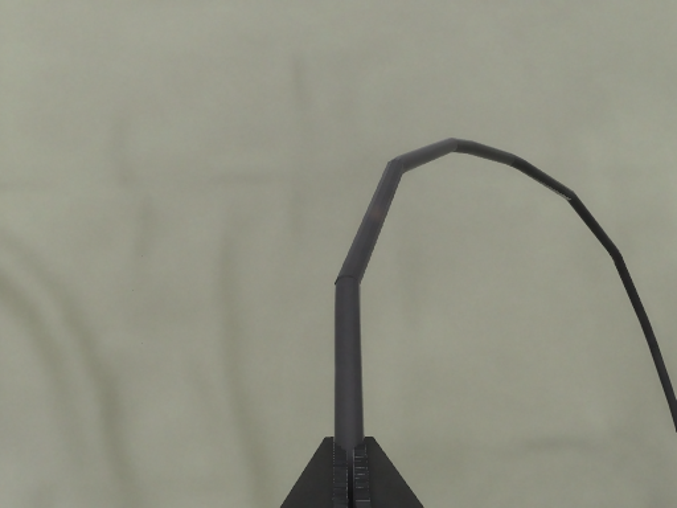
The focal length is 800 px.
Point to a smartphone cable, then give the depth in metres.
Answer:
(374, 221), 0.150 metres

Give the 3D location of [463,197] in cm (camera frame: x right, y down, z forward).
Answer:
(7.7, -3.5, 49.3)

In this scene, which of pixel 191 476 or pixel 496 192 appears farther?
pixel 496 192

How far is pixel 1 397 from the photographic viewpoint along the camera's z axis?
39.5 cm

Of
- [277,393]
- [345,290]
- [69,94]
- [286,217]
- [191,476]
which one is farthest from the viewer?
[69,94]

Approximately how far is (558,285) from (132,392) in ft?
0.800

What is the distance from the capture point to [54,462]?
0.380 metres

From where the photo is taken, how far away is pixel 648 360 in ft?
1.448

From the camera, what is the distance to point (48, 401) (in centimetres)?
39.6

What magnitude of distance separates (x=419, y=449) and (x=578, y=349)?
4.30 inches

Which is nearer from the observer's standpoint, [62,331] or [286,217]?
[62,331]

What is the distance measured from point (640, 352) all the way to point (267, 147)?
0.250 metres

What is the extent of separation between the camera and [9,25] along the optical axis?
539 mm

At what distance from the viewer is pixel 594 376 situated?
1.420 ft

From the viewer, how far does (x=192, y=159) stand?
0.489 metres

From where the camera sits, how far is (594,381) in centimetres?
43.1

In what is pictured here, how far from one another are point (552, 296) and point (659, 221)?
0.097 metres

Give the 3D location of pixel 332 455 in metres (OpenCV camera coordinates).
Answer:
(-0.001, 0.026, 0.105)
